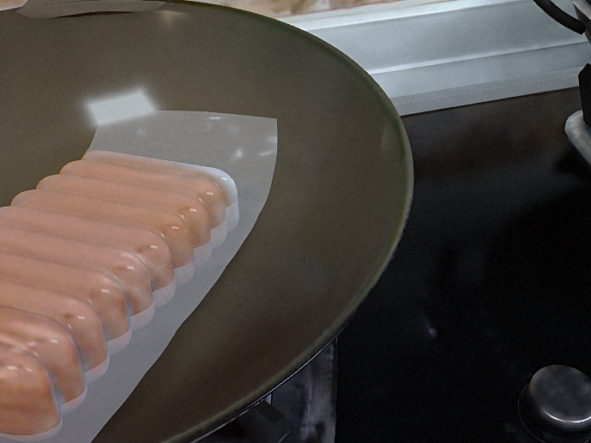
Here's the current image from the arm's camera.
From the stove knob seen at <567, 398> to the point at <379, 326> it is 129 millimetres.
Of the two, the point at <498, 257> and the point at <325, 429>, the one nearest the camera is the point at <325, 429>.
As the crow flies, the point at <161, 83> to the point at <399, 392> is 263 millimetres.
